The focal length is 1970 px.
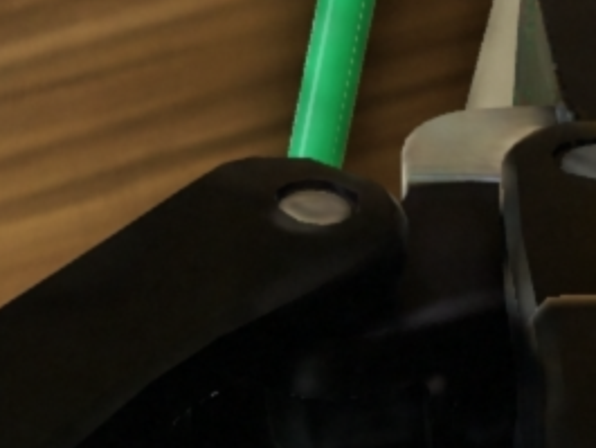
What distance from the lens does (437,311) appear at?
120 millimetres

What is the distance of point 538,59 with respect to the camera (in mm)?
155

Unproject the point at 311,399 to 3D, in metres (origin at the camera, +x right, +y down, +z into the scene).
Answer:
(0.001, 0.011, 0.122)

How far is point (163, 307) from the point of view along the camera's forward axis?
10.9 centimetres

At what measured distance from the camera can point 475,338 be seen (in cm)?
12.1

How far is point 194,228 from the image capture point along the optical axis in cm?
11.6

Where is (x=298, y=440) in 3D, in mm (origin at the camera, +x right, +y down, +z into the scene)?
(0, 14, 124)

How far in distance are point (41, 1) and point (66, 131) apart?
2.1cm

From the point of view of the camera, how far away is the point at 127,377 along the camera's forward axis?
0.103m

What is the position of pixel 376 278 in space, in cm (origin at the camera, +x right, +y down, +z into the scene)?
(0.5, 0.3, 11.6)

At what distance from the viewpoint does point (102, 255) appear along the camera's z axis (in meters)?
0.114

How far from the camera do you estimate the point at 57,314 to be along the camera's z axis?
109mm

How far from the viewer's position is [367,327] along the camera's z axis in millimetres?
118
